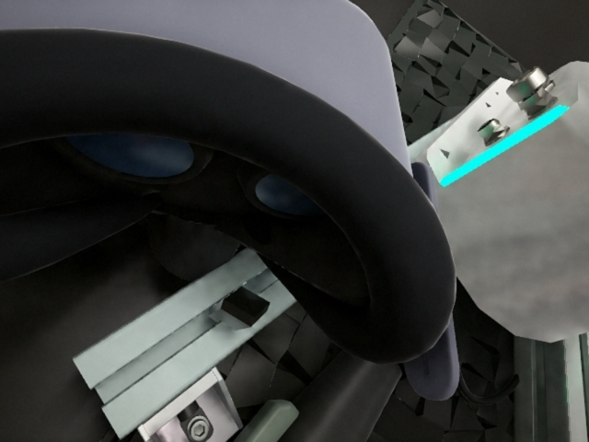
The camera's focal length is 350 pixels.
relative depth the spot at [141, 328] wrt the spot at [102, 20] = 58 millimetres
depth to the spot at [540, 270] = 192 millimetres
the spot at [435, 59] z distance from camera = 392 millimetres
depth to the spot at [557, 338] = 229 millimetres
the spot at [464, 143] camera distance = 262 millimetres
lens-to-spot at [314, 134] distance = 93 millimetres
